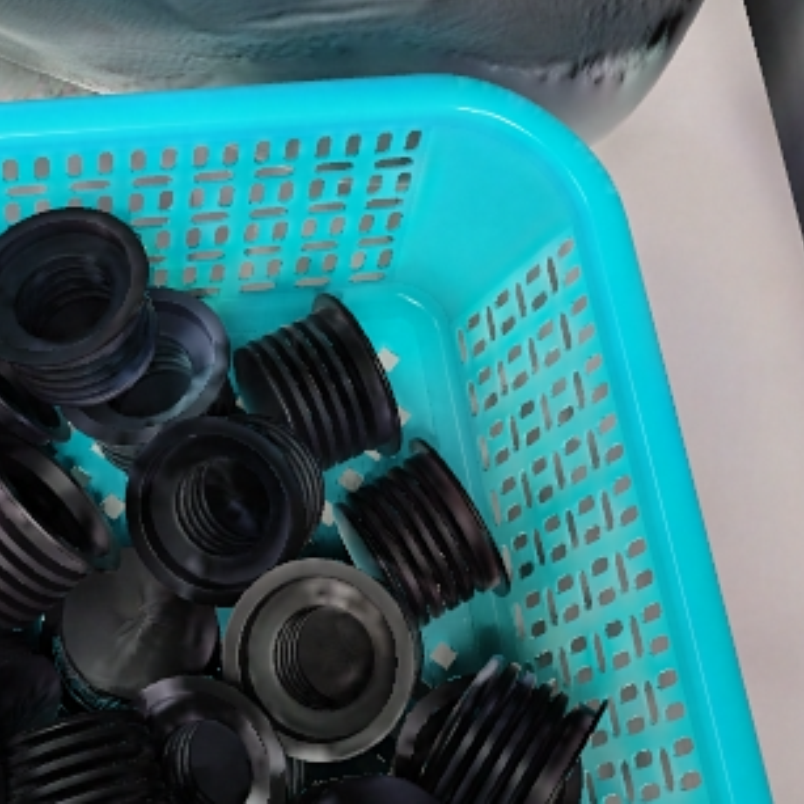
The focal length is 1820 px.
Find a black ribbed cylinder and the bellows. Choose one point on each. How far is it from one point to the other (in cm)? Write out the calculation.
Black ribbed cylinder: pixel (182, 522), depth ≈ 36.5 cm
Bellows: pixel (30, 501), depth ≈ 36.9 cm
Offset across the image ≈ 3.1 cm
Depth offset = 36.9 − 36.5 = 0.4 cm
Straight-line distance = √(offset across the image² + depth offset²) = √(3.1² + 0.4²) = 3.1 cm
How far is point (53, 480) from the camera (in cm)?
37.2
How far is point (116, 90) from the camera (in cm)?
41.5
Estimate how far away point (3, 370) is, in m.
0.391
